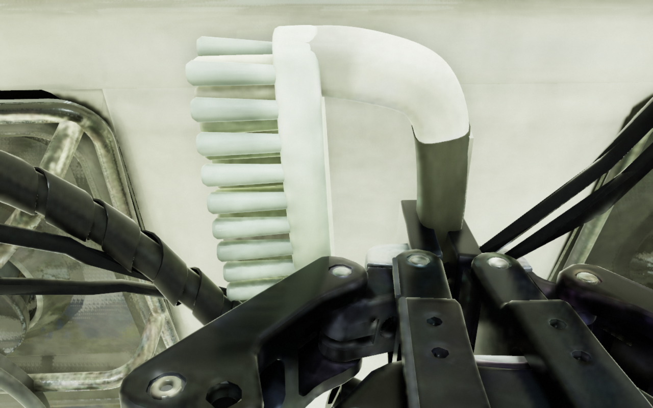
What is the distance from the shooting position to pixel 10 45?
0.509 ft

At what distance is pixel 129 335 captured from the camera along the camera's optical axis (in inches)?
11.65

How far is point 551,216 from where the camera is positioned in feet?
0.699

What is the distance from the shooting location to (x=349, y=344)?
0.409 ft

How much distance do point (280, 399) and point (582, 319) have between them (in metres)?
0.068

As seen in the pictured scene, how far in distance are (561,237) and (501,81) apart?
3.34 inches

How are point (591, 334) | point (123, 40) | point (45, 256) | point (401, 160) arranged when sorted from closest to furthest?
point (591, 334) → point (123, 40) → point (401, 160) → point (45, 256)

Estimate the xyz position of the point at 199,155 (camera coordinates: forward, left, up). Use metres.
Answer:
(0.184, 0.043, 0.017)

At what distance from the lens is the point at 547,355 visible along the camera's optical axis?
9.0cm

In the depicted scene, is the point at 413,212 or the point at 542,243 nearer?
the point at 542,243

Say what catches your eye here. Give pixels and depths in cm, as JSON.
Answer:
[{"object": "grate", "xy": [69, 141], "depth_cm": 15.9}, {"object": "scrubbing brush", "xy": [265, 103], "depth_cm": 12.0}]

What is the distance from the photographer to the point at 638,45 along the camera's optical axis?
166 mm

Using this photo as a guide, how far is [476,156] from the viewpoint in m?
0.191

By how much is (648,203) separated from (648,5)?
11.8 cm

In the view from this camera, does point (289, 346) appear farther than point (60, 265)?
No

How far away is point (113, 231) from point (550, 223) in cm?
10.6

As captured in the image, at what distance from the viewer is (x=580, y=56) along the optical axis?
16.8 cm

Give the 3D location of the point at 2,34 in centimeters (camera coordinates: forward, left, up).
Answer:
(15.3, 9.1, 4.8)
